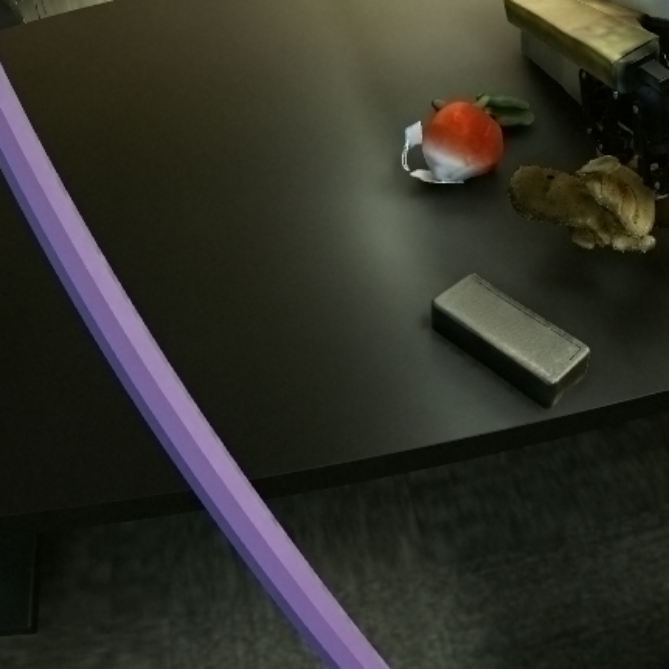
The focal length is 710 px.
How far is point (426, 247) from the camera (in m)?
0.66
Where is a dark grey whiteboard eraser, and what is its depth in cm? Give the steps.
Location: (514, 345)
Opposite edges: (444, 290), (575, 384)
Size in the image = √((575 - 444)² + (384 - 290)²) = 161 px
Actual size ≈ 12.9 cm
Distance from the camera = focal length · actual size / size in the image = 710 · 12.9 / 161 = 56.9 cm
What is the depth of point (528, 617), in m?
1.10
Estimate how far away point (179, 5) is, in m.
1.25
